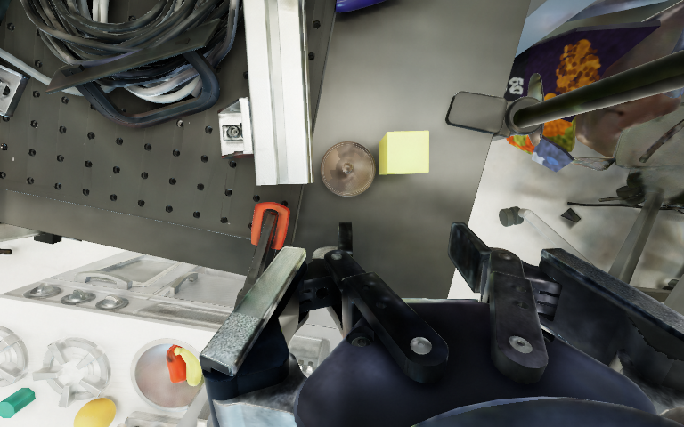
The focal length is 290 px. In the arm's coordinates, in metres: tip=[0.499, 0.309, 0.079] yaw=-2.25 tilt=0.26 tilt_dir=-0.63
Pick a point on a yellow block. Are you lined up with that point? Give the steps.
Yellow block: pixel (397, 158)
Going straight down, the gripper lands at: (380, 210)
Offset right in the image ≈ 0.005 m
Offset up in the image ≈ 0.044 m
Image right, in the arm's axes = (cos(yaw), sin(yaw)) = (cos(-2.25), sin(-2.25)) = (-0.628, -0.778)
Image up, in the arm's axes = (-sin(yaw), cos(yaw)) = (0.778, -0.628)
Move = offset right · image right + offset up · image up = 0.005 · (-0.628, -0.778) + 0.044 · (0.778, -0.628) = (0.031, -0.032) m
Goal = tip + move = (0.499, 0.309) + (0.031, -0.032) = (0.530, 0.277) m
Length of the move = √(0.031² + (-0.032)²) = 0.045 m
Lined up (within 0.02 m)? 0.045 ≥ 0.02, so no
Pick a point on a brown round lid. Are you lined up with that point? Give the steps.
Brown round lid: pixel (358, 168)
Going straight down, the gripper lands at: (380, 210)
Offset right in the image ≈ -0.021 m
Offset up in the image ≈ 0.038 m
Image right, in the arm's axes = (cos(yaw), sin(yaw)) = (cos(-2.25), sin(-2.25)) = (-0.628, -0.778)
Image up, in the arm's axes = (-sin(yaw), cos(yaw)) = (0.778, -0.628)
Move = offset right · image right + offset up · image up = -0.021 · (-0.628, -0.778) + 0.038 · (0.778, -0.628) = (0.043, -0.008) m
Goal = tip + move = (0.499, 0.309) + (0.043, -0.008) = (0.542, 0.301) m
Length of the move = √(0.043² + (-0.008)²) = 0.044 m
Lined up (within 0.02 m)? 0.044 ≥ 0.02, so no
